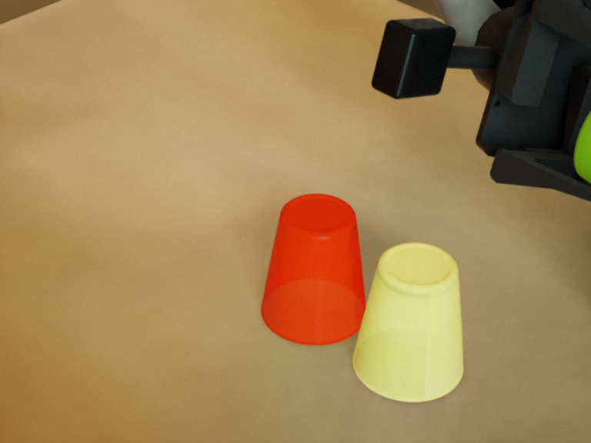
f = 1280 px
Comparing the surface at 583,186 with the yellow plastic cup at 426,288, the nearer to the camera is the surface at 583,186.
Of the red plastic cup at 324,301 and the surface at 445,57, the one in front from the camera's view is the surface at 445,57.
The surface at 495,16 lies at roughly 31 inches from the camera.
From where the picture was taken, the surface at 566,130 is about 30 inches away.
